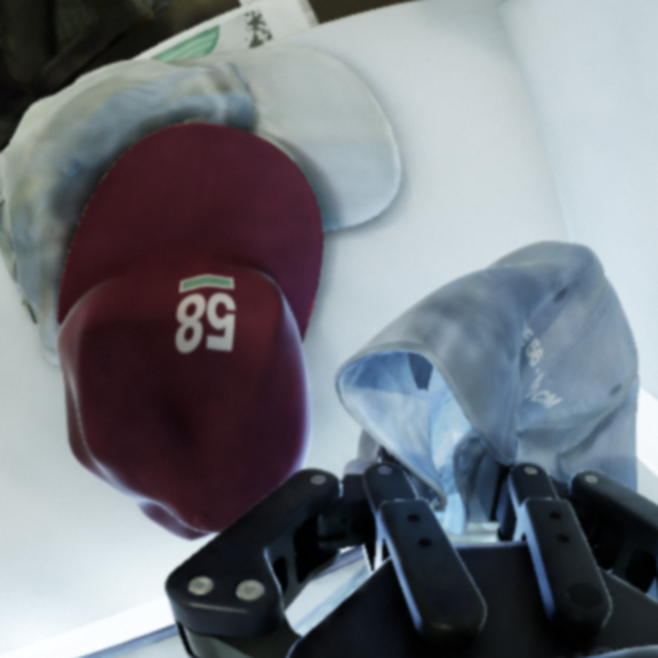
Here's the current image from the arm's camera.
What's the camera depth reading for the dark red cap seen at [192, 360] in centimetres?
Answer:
Around 23.6 cm.
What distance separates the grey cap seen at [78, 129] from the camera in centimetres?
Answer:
Its depth is about 21.2 cm.
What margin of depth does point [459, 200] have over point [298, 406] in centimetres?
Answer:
I'd say 6.3 cm.
